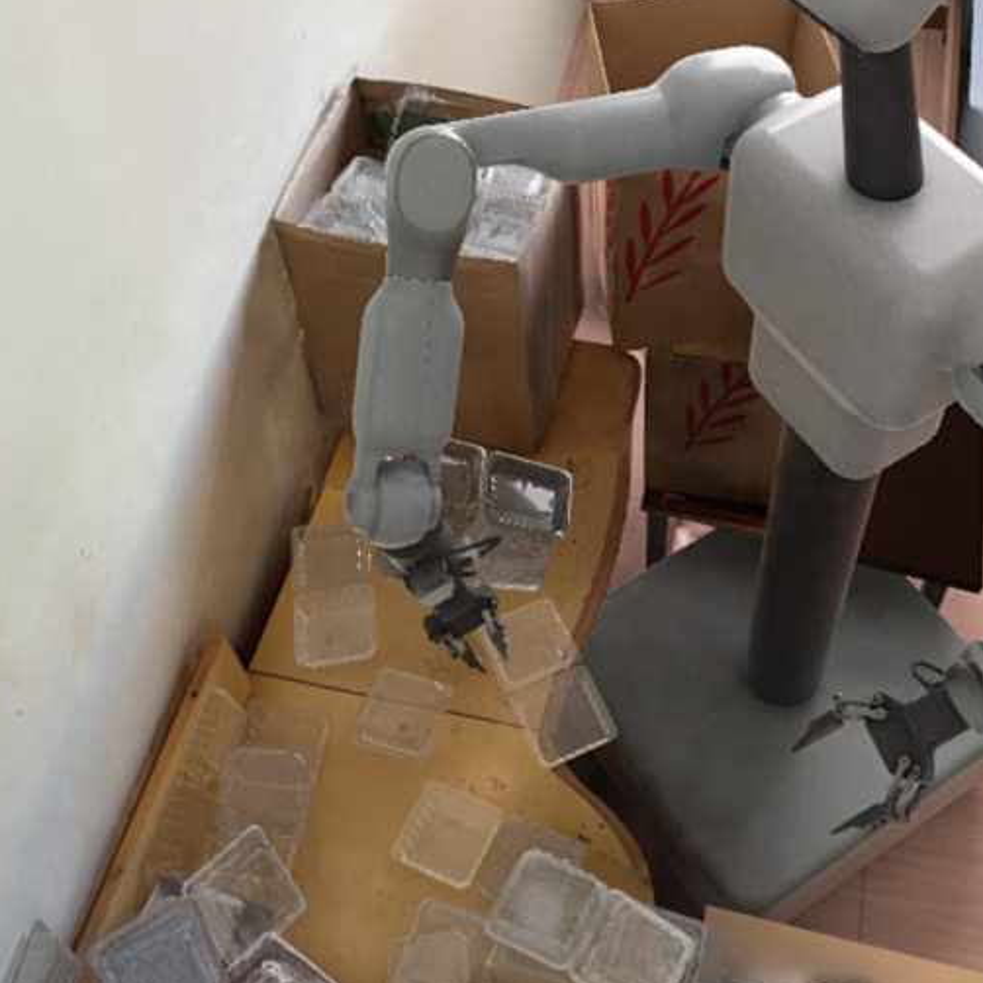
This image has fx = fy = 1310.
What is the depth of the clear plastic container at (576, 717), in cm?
165.2
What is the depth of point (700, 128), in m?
1.36
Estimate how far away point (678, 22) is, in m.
1.86
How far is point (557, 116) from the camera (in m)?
1.36
